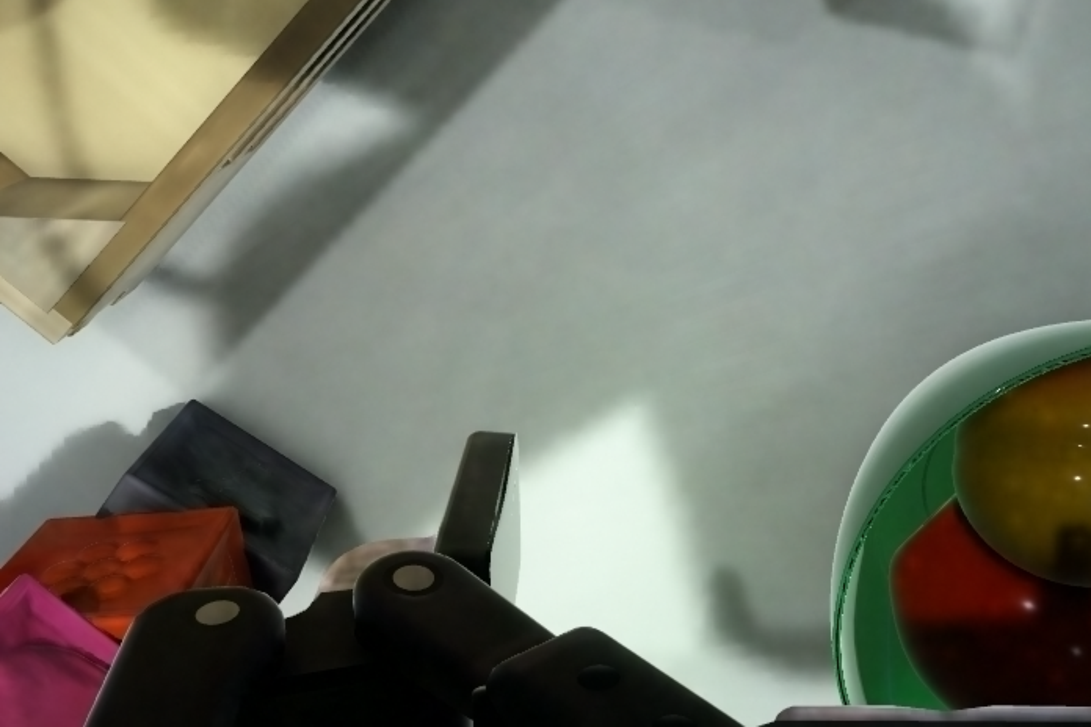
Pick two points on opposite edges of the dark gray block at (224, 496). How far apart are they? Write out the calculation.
Physical span ≈ 5.4 cm
Edges: (139, 456), (315, 539)
Span in pixels = √((315 - 139)² + (539 - 456)²) = 195 px
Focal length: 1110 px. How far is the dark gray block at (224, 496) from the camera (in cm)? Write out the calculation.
Depth = focal length · physical span / span in pixels = 1110 · 5.4 / 195 = 30.7 cm
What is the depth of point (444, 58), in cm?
31.3
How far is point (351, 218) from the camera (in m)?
0.329
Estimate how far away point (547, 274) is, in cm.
33.5
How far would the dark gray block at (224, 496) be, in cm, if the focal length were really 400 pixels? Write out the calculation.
Depth = focal length · physical span / span in pixels = 400 · 5.4 / 195 = 11.1 cm
